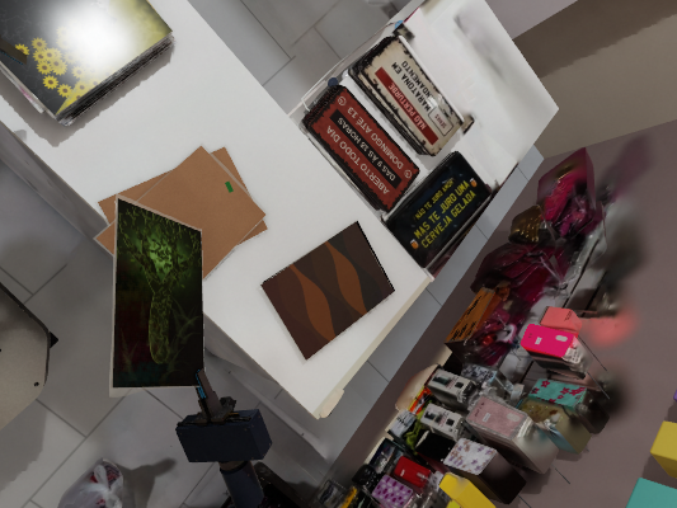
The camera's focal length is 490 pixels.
> How far apart are the flat rectangular panel located at (324, 278) and the dark green plaque located at (164, 262) in real space, point to point (cm)?
42.0 centimetres
> Range to the flat rectangular panel located at (324, 278) (cm)?
114.2 centimetres
> what depth is the spot at pixel (459, 219) at
Report lengths in cm.
134.7 centimetres
